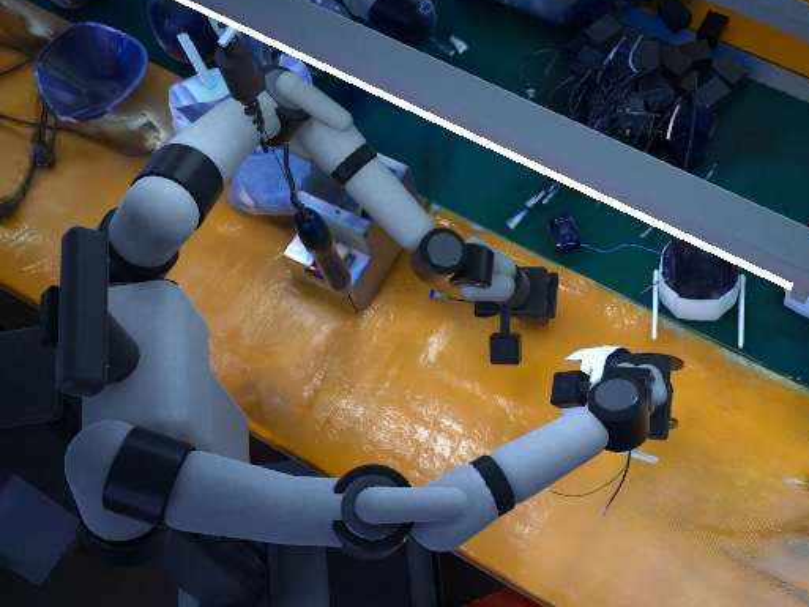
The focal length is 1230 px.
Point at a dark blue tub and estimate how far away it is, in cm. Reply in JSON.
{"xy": [98, 62], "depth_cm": 212.4}
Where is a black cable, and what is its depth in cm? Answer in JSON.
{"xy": [43, 160], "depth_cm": 204.4}
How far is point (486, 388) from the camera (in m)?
1.830
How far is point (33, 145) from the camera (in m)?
2.084
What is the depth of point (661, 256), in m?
1.847
